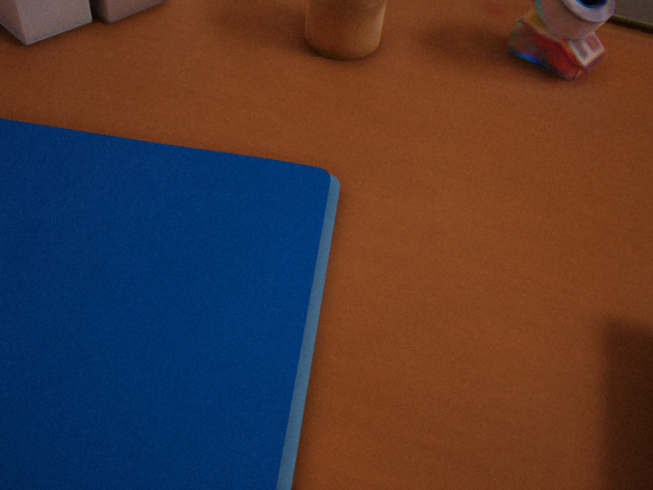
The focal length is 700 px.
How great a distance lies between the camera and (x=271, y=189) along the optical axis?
356mm

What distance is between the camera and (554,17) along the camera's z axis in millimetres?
429

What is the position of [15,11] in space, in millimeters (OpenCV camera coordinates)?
(-185, -139, 414)

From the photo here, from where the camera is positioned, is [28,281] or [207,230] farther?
[207,230]

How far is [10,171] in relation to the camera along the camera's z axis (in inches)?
13.83

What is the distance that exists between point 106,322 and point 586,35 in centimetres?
33.8

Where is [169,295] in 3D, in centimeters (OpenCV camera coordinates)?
(-7.0, 2.3, 31.3)

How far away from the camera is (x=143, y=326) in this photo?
30.1cm

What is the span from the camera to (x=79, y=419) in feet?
0.88

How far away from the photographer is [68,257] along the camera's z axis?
323 millimetres

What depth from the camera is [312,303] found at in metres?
0.32

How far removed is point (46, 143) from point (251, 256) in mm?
129

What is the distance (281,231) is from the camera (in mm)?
341

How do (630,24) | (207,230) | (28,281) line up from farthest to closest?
(630,24)
(207,230)
(28,281)

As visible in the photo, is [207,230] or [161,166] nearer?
[207,230]

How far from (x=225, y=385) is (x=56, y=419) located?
66mm

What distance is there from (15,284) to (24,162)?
2.97 inches
